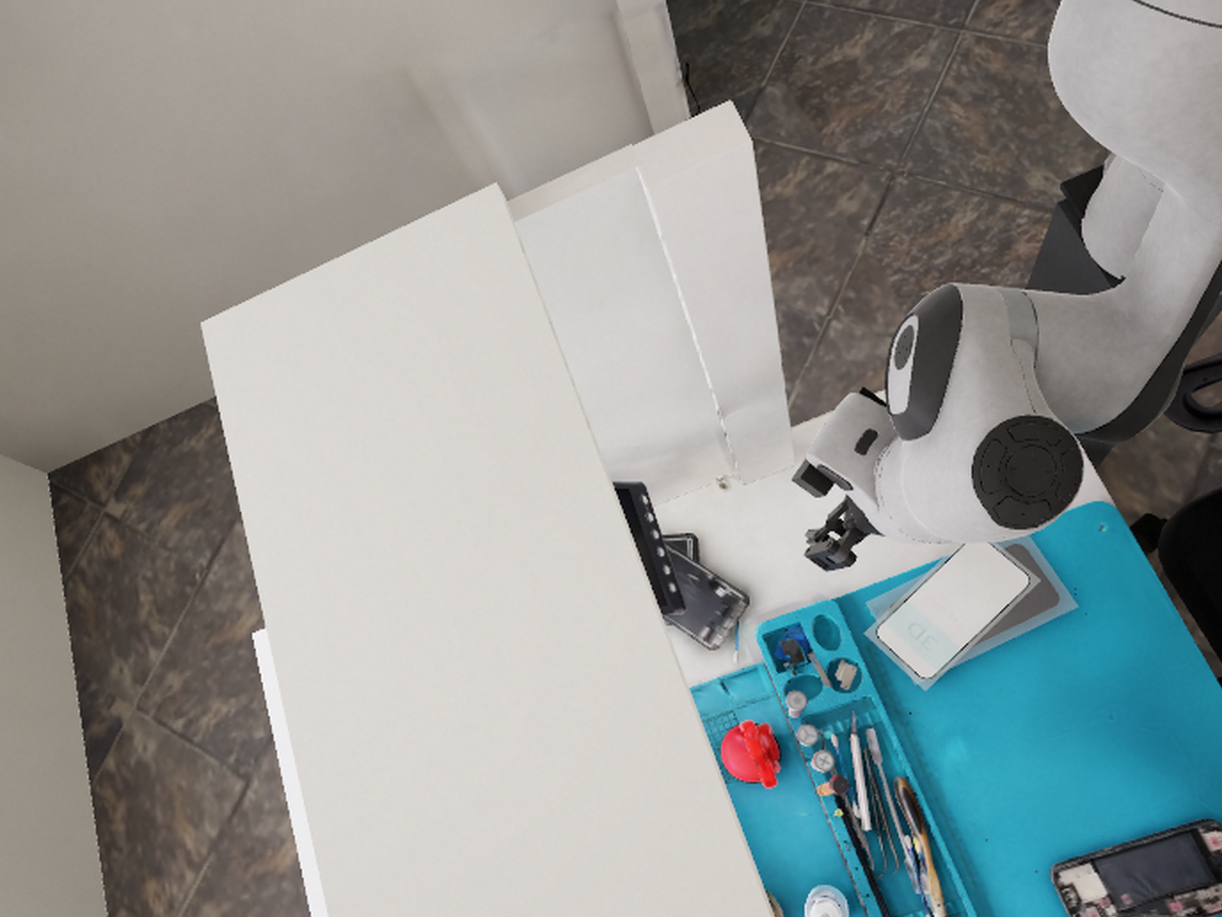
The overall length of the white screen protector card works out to 155mm.
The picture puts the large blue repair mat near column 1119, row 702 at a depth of 932mm.
